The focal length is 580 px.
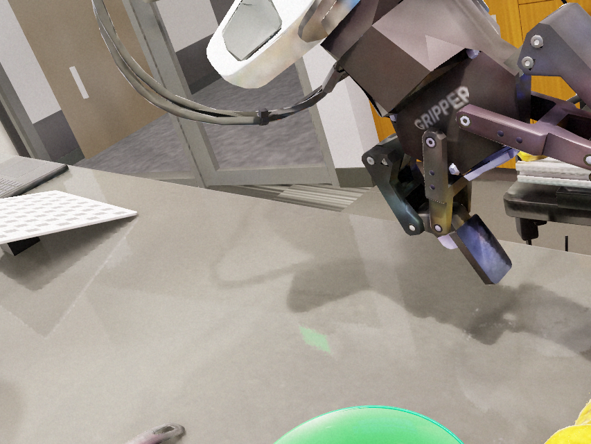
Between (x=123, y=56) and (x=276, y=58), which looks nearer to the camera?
(x=276, y=58)

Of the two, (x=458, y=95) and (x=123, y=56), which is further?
(x=123, y=56)

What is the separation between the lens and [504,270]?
339mm

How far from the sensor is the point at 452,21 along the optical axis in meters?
0.264

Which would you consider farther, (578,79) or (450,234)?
(450,234)

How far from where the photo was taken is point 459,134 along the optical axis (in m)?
0.295

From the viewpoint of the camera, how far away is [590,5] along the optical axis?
6.101 feet

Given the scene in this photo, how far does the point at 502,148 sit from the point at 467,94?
0.043m

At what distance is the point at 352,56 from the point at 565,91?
2.024m

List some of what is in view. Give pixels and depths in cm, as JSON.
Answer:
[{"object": "checkerboard", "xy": [18, 227], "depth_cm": 72.9}]

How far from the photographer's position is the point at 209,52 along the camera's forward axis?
0.942ft

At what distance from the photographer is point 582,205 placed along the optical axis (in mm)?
659

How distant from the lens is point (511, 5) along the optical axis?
202.7 centimetres

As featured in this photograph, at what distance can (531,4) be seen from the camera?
1982 mm

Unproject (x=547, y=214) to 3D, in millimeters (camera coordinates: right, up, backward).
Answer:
(299, 9, -702)

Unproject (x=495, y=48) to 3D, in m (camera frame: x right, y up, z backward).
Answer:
(0.091, 0.079, -0.269)

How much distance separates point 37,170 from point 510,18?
1.668 meters

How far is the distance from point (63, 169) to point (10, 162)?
25.8 cm
